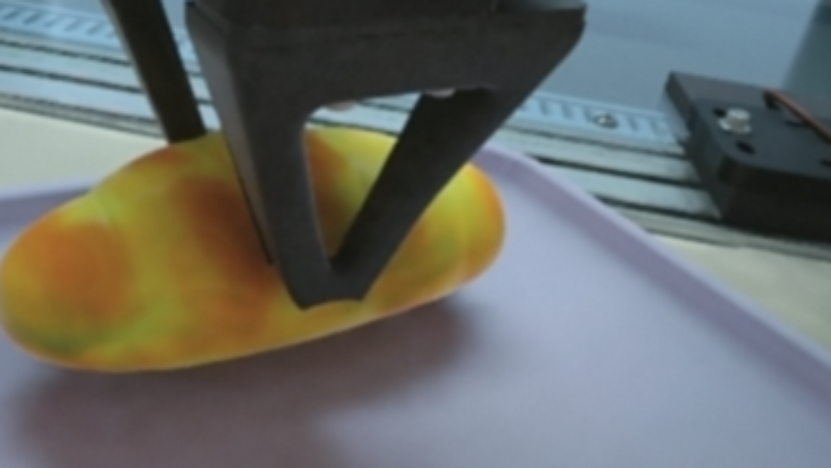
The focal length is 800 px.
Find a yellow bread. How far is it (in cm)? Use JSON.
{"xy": [172, 293], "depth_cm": 15.7}
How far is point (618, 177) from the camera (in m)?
0.334
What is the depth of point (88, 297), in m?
0.154
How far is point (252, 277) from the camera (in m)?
0.163
